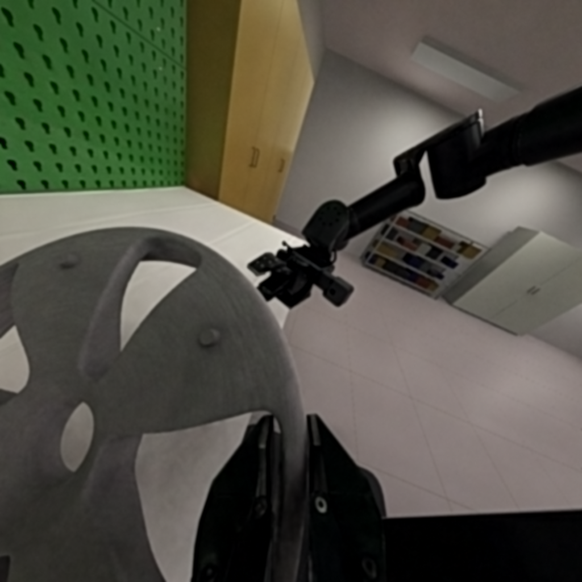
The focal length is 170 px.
In terms of depth, which comes first from the camera: point (x=200, y=409) or point (x=344, y=237)? Use a full sentence.
Of point (x=200, y=409) and point (x=344, y=237), nearest the camera position is point (x=200, y=409).
In terms of depth, which comes first from the camera: point (x=400, y=543) or point (x=201, y=21)? Use a full sentence.
Of point (x=400, y=543) and point (x=201, y=21), nearest the camera position is point (x=400, y=543).
In terms of depth, which comes first from the camera: point (x=87, y=174) or point (x=267, y=343)? Use a full sentence.
Of point (x=87, y=174) and point (x=267, y=343), nearest the camera position is point (x=267, y=343).
